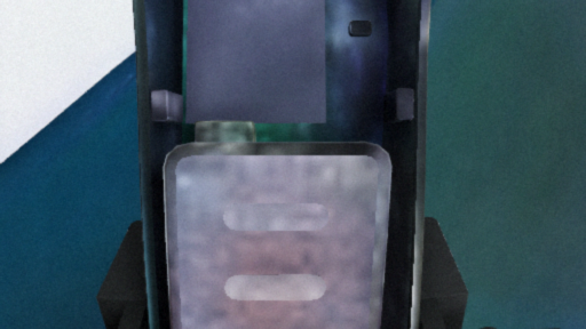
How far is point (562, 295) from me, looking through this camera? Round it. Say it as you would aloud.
Thirty centimetres

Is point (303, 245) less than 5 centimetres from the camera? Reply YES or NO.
NO

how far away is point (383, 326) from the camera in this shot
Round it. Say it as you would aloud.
Nine centimetres

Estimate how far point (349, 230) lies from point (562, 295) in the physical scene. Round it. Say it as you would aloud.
Twenty-eight centimetres

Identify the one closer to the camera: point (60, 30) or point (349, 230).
Point (349, 230)

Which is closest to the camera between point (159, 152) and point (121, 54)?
Point (159, 152)

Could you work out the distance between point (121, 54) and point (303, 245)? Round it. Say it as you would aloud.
Fifteen centimetres

